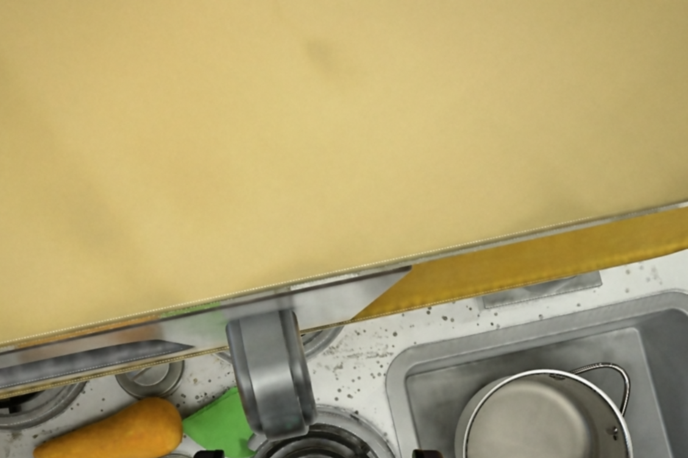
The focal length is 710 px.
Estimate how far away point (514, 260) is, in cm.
29.8
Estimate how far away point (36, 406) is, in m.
0.531
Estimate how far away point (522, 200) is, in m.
0.120
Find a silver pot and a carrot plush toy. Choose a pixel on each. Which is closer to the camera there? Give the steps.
Silver pot: pixel (506, 447), depth ≈ 59.5 cm
Carrot plush toy: pixel (142, 424), depth ≈ 49.5 cm
Comparison: 49.5 < 59.5
Closer to the camera: carrot plush toy
